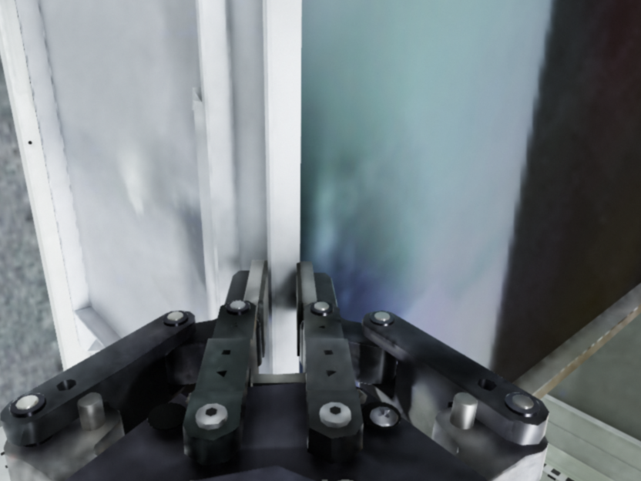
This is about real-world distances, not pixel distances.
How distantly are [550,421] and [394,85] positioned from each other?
36.03 inches

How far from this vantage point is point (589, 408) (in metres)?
0.907

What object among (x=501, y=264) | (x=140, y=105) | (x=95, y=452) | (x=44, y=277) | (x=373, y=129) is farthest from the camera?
(x=44, y=277)

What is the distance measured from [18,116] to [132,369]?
87.2cm

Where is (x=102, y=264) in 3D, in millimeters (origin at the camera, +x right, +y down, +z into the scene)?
(-179, 20, 406)

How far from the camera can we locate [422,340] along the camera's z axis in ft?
0.475

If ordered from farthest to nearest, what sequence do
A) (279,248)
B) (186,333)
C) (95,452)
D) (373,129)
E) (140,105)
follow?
(140,105)
(373,129)
(279,248)
(186,333)
(95,452)

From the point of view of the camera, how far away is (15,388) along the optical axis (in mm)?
999

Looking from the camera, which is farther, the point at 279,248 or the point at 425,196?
the point at 425,196

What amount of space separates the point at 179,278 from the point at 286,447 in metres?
0.206

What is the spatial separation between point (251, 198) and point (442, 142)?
0.364ft

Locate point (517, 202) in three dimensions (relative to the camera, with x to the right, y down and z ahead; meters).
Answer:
(0.129, -0.025, 0.341)

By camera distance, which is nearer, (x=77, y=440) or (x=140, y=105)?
(x=77, y=440)

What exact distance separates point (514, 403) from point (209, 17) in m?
0.162

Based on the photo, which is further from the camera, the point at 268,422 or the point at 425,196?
the point at 425,196

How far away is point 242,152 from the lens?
20.7 cm

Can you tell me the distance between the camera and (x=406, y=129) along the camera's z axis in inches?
9.50

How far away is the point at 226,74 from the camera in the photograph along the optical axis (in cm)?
19.8

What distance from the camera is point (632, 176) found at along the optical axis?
48.5 cm

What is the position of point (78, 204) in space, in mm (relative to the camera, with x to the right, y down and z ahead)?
(-203, -30, 415)

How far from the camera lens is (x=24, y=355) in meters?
0.993

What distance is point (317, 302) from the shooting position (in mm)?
160

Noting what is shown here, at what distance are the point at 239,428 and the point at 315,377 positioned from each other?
0.94 inches
